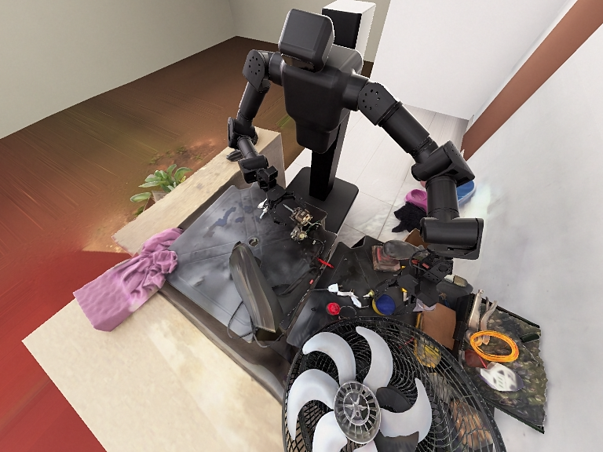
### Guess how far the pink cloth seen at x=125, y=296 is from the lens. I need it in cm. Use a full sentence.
From the lens, the pink cloth seen at x=125, y=296 is about 70.2 centimetres away.

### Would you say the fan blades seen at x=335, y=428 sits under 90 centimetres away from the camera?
yes

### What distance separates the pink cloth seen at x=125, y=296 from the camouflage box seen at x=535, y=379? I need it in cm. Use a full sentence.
The straight-line distance between the pink cloth seen at x=125, y=296 and the camouflage box seen at x=535, y=379 is 143.0 centimetres.

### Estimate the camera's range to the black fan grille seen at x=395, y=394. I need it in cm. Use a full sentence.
The camera sees the black fan grille seen at x=395, y=394 at a depth of 50.4 centimetres.

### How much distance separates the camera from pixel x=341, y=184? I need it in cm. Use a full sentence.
Pixel x=341, y=184 sits 156.7 centimetres from the camera.

